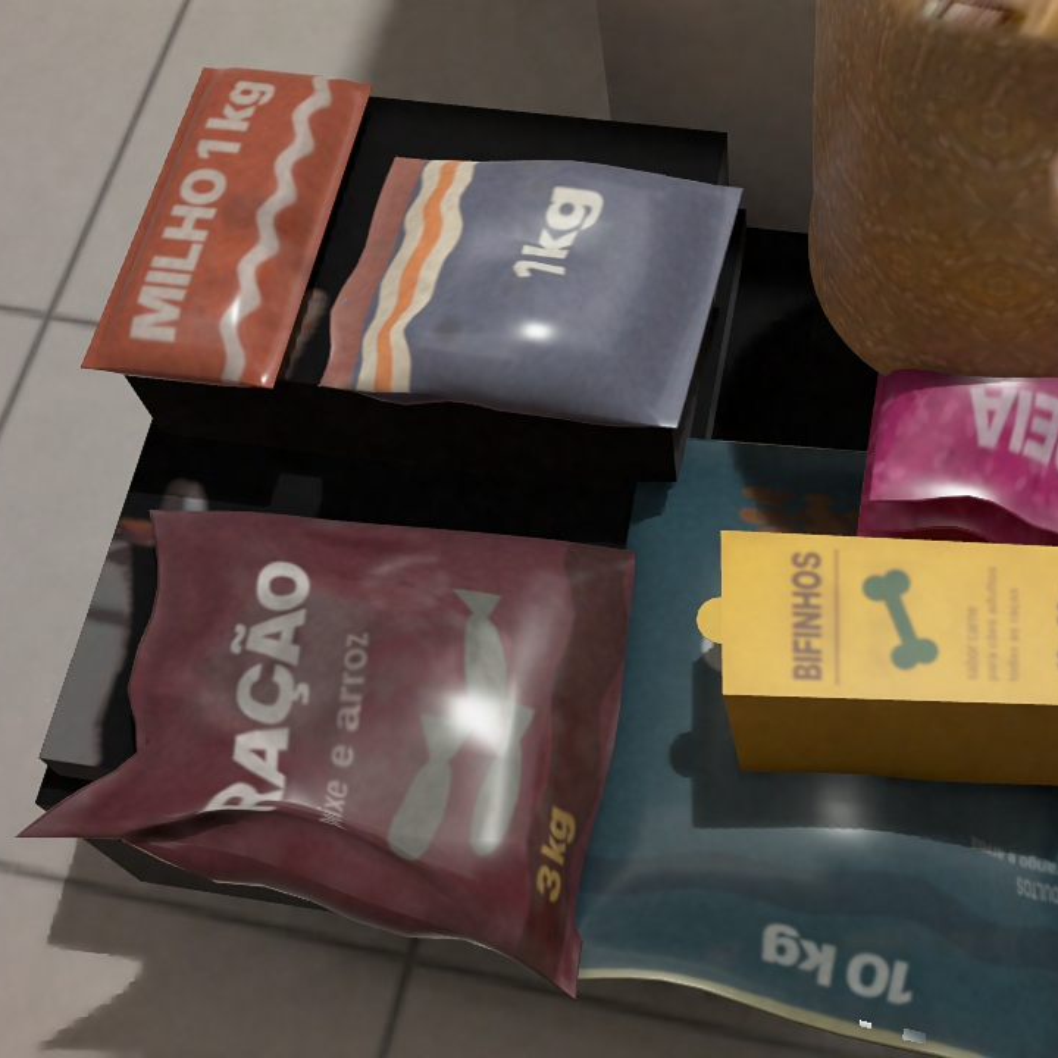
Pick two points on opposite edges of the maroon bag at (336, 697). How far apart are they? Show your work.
True size: about 29.8 cm
Opposite edges: (141, 640), (606, 776)
Size in pixels = sqrt((606 - 141)^2 + (776 - 640)^2) = 484 px
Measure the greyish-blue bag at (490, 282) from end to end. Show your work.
True size: about 21.1 cm
Opposite edges: (358, 262), (708, 316)
Size in pixels = sqrt((708 - 358)^2 + (316 - 262)^2) = 354 px
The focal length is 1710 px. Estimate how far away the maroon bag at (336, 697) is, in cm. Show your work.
Distance from the camera = focal length * true size / size in pixels = 1710 * 29.8 / 484 = 105.3 cm
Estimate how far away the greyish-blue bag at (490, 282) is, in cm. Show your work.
Distance from the camera = focal length * true size / size in pixels = 1710 * 21.1 / 354 = 101.9 cm
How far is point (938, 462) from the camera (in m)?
0.900
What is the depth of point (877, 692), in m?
0.856
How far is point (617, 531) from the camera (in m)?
1.091
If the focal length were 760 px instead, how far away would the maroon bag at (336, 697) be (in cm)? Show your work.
Distance from the camera = focal length * true size / size in pixels = 760 * 29.8 / 484 = 46.8 cm
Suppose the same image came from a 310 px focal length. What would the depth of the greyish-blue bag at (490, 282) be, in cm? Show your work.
Distance from the camera = focal length * true size / size in pixels = 310 * 21.1 / 354 = 18.5 cm
